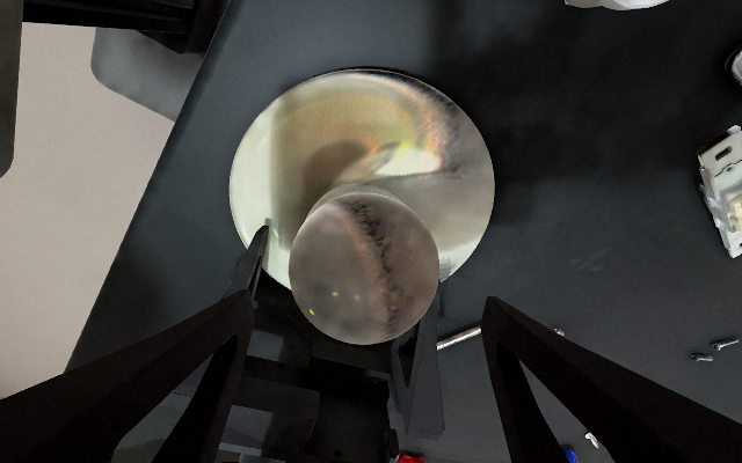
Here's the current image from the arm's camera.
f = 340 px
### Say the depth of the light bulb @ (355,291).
about 10.7 cm

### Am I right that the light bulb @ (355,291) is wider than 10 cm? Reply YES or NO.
NO

